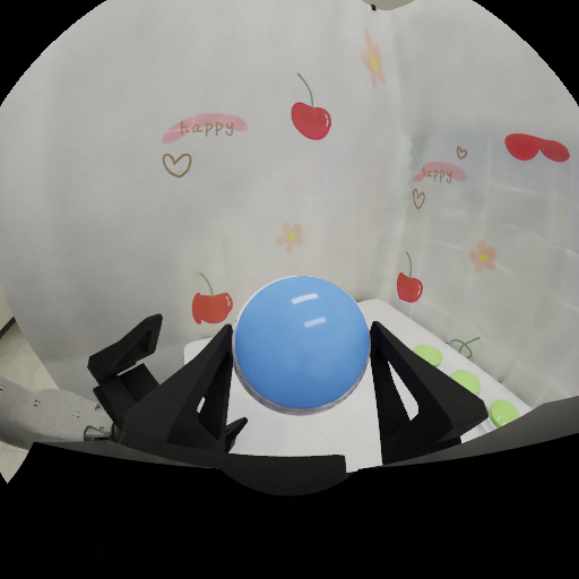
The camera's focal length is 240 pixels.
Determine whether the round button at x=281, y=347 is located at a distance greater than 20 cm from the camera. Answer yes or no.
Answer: no
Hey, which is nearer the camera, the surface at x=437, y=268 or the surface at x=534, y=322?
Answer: the surface at x=534, y=322
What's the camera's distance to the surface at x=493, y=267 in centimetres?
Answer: 36.4 cm
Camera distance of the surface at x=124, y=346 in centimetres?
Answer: 13.4 cm
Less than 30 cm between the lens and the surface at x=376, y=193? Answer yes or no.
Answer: no
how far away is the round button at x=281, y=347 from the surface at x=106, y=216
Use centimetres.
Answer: 44.9 cm
